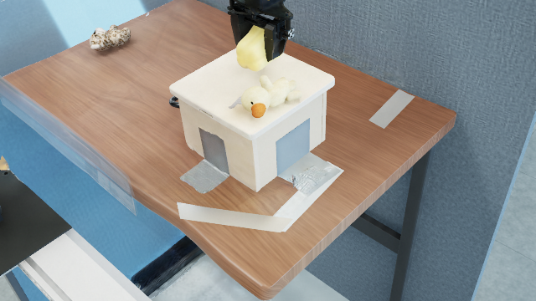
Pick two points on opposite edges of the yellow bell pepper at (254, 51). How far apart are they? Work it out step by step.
True size ≈ 4.4 cm
Edge pixels: (243, 36), (265, 66)
Size in pixels = √((265 - 243)² + (66 - 36)²) = 37 px
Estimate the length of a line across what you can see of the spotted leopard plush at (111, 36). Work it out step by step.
True size ≈ 7.1 cm
Edge pixels: (89, 41), (130, 33)
Size in pixels = √((130 - 89)² + (41 - 33)²) = 42 px
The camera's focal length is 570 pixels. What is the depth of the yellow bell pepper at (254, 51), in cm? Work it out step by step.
Depth = focal length · true size / size in pixels = 570 · 4.4 / 37 = 67.8 cm
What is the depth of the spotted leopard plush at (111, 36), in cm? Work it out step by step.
Depth = focal length · true size / size in pixels = 570 · 7.1 / 42 = 96.4 cm
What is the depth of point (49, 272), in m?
0.608
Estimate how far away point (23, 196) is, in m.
0.695
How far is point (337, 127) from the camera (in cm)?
78.9
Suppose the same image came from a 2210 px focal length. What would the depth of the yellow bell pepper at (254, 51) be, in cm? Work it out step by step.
Depth = focal length · true size / size in pixels = 2210 · 4.4 / 37 = 262.8 cm
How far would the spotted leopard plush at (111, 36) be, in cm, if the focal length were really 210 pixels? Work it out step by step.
Depth = focal length · true size / size in pixels = 210 · 7.1 / 42 = 35.5 cm
